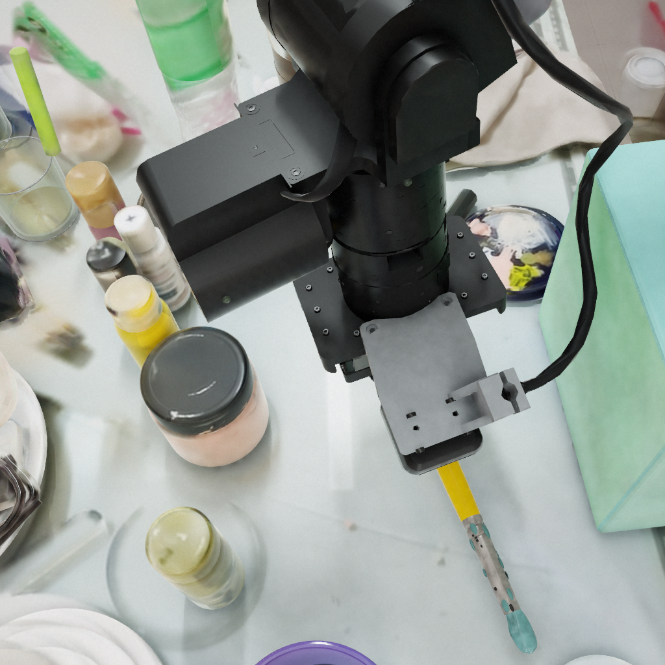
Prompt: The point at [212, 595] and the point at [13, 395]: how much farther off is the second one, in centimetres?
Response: About 6.3 centimeters

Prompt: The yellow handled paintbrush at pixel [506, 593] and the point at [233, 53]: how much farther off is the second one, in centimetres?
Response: About 14.2 centimeters

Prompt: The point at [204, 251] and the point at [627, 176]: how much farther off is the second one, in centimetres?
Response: About 8.6 centimeters

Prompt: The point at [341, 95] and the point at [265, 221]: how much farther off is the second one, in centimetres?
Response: About 5.2 centimeters

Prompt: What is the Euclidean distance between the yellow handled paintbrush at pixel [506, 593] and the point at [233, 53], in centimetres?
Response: About 40.8 centimeters

